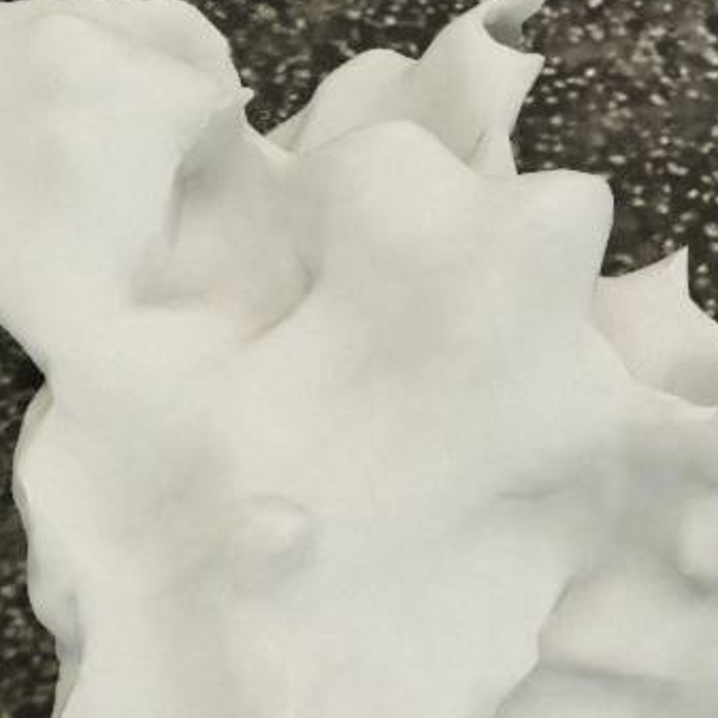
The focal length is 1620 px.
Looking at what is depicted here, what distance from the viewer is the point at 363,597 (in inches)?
6.58

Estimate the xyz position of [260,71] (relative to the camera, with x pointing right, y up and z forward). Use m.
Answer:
(-0.017, 0.051, 0.283)

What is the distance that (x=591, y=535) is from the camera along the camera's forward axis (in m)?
0.18

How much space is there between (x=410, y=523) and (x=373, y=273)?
0.03 metres

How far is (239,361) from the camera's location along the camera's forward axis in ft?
0.57

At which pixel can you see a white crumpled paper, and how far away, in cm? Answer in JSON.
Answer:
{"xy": [467, 495], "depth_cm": 16.6}

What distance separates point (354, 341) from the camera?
16.9 cm

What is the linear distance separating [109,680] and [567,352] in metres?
0.06

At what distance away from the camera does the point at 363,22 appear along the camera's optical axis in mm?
291

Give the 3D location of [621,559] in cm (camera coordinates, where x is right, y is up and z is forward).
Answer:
(2.9, -2.2, 17.9)

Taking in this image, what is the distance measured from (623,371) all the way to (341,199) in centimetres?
3.4

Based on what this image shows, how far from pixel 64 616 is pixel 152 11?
7.4 cm

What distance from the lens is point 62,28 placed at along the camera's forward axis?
0.591 ft

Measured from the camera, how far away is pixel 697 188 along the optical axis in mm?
271

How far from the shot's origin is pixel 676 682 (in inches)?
7.27
